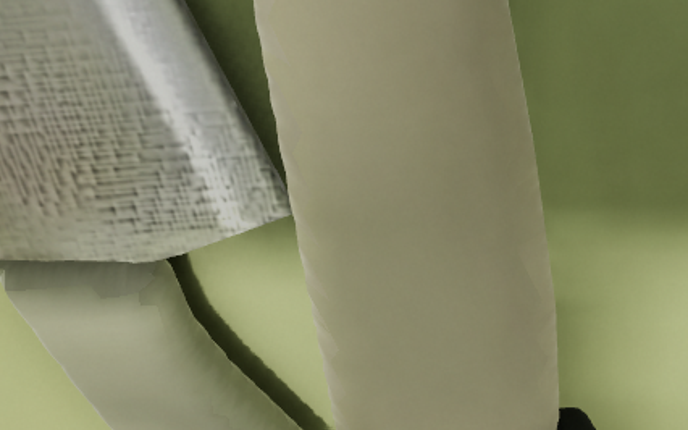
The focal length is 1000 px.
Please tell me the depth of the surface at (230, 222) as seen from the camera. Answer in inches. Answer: 7
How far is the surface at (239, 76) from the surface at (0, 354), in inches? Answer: 3
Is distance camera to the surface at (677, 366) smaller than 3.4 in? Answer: No.
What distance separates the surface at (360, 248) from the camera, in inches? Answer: 3
